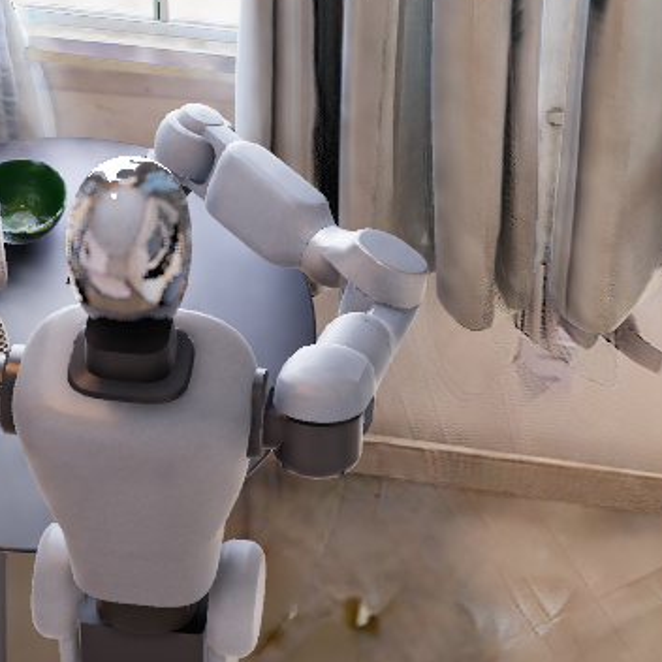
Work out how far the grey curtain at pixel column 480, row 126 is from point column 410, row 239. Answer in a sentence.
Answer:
I get 0.35 m.
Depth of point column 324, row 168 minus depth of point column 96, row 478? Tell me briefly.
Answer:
About 0.83 m.
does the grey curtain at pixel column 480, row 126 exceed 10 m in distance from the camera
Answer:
no
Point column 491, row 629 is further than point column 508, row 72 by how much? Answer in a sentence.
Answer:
It's 0.71 m farther away.
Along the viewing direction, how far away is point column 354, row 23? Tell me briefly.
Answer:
Estimated at 4.29 m.
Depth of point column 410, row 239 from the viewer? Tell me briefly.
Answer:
4.70 m from the camera.
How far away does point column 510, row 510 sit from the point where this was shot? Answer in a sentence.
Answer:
It's roughly 5.19 m from the lens.
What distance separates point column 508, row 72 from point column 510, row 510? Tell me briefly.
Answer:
Around 1.06 m.
